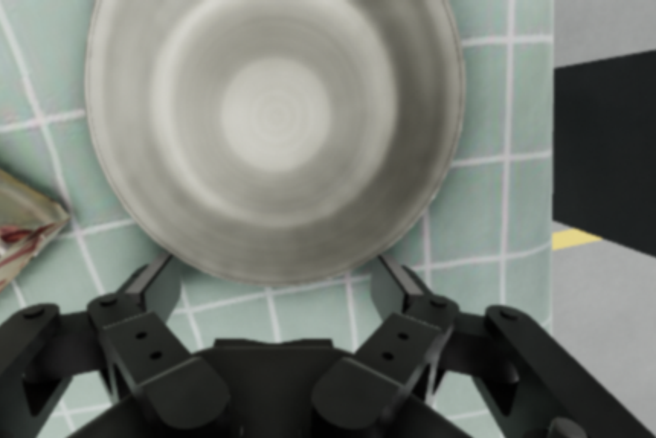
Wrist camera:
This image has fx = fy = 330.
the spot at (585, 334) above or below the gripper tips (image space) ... below
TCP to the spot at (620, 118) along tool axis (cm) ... 11.3
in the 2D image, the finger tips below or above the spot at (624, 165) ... below
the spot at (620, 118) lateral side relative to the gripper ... right
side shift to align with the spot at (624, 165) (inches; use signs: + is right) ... 10.2
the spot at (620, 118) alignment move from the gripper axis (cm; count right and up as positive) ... 25.3, 6.6
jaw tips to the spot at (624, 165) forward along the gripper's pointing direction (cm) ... 10.6
